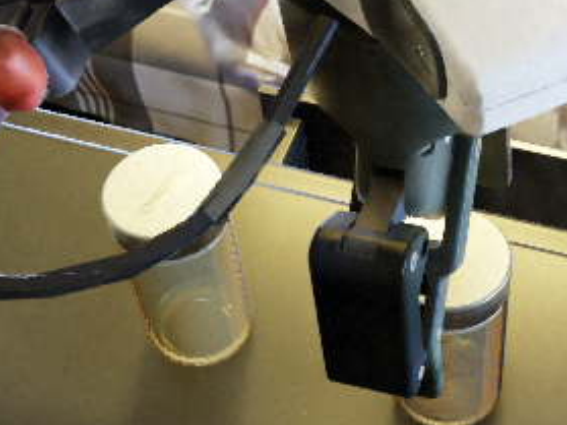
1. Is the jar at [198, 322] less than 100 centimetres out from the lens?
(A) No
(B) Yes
B
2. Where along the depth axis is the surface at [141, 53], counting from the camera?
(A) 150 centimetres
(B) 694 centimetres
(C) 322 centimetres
A
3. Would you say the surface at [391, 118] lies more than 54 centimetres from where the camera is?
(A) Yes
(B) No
B
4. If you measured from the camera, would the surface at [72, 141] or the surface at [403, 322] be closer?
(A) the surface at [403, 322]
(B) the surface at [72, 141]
A
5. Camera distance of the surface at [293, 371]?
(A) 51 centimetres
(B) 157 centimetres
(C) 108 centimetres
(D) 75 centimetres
A
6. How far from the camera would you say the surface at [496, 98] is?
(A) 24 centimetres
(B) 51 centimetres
A
